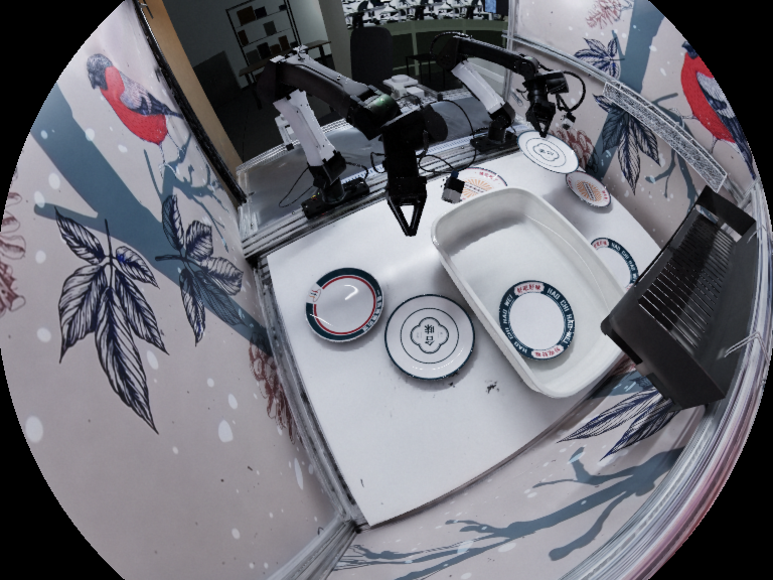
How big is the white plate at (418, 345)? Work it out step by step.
Actual size ~ 17.8 cm
Opposite edges: (384, 337), (474, 337)
Size in pixels = 474 - 384 = 90 px
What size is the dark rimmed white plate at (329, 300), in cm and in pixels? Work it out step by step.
Actual size ~ 18.0 cm
Opposite edges: (303, 304), (383, 304)
Size in pixels = 383 - 303 = 80 px
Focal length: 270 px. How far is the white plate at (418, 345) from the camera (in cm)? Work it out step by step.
Distance from the camera = focal length * actual size / size in pixels = 270 * 17.8 / 90 = 53.4 cm
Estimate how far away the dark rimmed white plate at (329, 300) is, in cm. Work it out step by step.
Distance from the camera = focal length * actual size / size in pixels = 270 * 18.0 / 80 = 60.8 cm
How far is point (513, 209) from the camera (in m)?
0.635
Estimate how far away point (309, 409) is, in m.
0.527
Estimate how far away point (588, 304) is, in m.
0.506
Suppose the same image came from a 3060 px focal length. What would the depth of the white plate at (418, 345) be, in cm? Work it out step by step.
Distance from the camera = focal length * actual size / size in pixels = 3060 * 17.8 / 90 = 605.2 cm
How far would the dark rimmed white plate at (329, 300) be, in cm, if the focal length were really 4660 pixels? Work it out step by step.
Distance from the camera = focal length * actual size / size in pixels = 4660 * 18.0 / 80 = 1048.5 cm
